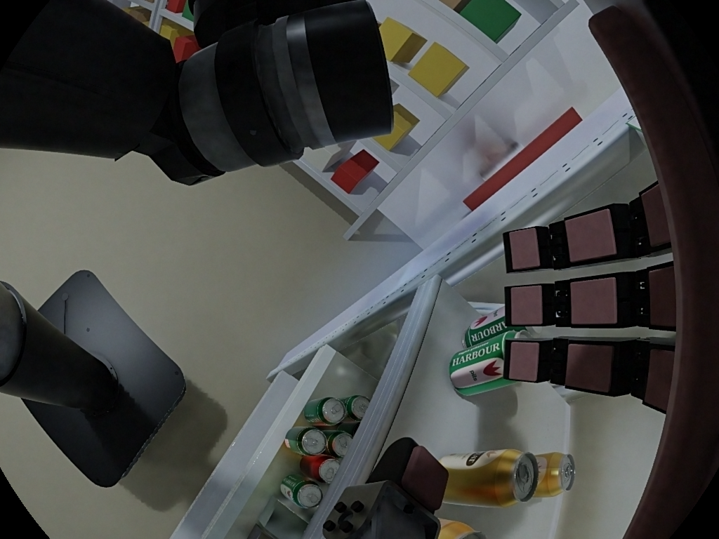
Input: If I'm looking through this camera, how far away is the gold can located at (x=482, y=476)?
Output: About 0.205 m.
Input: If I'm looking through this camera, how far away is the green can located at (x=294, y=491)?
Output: About 0.431 m.
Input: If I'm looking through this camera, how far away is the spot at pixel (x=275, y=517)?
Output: About 0.407 m.
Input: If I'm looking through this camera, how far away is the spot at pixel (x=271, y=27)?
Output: About 0.117 m.
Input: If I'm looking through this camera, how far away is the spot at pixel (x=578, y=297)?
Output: About 0.121 m.
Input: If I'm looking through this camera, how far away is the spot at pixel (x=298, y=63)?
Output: About 0.114 m.
